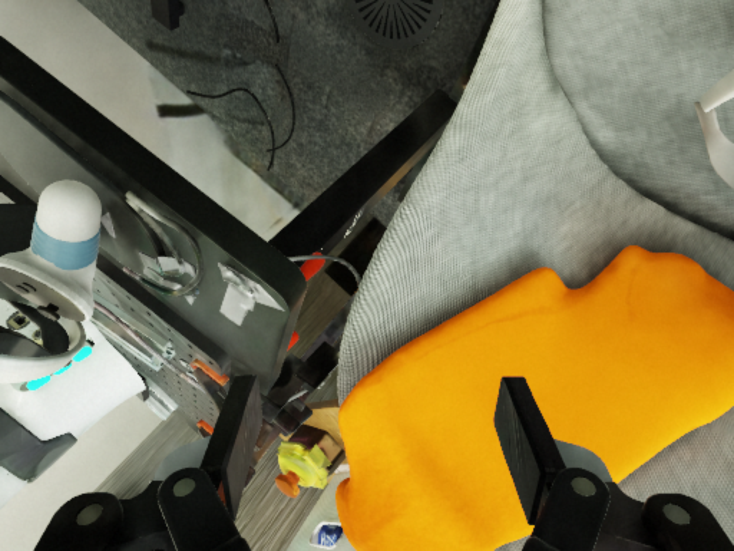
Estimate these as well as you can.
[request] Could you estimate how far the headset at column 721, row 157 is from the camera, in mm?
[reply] 336 millimeters from the camera.
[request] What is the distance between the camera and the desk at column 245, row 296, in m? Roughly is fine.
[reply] Roughly 0.34 meters.
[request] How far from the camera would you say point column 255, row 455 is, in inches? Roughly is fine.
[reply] Somewhere near 26 inches.
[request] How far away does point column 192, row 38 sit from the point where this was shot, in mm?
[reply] I'd say 1364 millimeters.
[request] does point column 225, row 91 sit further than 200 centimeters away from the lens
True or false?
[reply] false
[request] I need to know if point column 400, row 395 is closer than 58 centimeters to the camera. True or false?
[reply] true
